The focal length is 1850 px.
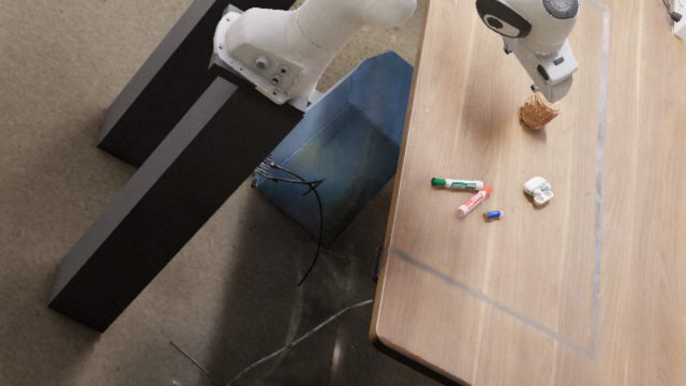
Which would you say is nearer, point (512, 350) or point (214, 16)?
point (512, 350)

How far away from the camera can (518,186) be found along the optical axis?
3.80 meters

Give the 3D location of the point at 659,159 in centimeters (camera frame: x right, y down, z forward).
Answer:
(70.6, -7.5, 412.8)

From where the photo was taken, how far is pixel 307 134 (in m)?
4.54

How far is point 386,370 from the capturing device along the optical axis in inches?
179.35

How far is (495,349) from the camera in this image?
3494 millimetres

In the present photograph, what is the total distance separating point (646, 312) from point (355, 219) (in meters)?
1.16

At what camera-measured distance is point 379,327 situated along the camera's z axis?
3.36 meters

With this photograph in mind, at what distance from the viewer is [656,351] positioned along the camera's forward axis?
375.3cm

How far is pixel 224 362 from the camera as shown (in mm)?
4283

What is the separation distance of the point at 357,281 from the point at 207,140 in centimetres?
112.0

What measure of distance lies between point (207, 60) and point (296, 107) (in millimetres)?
700

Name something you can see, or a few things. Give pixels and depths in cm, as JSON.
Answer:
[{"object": "green marker", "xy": [471, 183], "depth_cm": 369.3}, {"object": "red marker", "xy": [466, 205], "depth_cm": 364.9}]

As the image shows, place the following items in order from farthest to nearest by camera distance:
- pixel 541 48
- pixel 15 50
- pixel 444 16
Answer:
pixel 15 50
pixel 444 16
pixel 541 48

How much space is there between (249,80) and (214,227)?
1059 mm

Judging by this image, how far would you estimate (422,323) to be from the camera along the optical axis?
3424 millimetres

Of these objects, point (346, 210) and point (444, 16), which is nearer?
point (444, 16)

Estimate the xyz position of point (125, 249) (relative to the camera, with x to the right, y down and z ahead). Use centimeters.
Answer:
(-45.8, 11.9, 391.2)
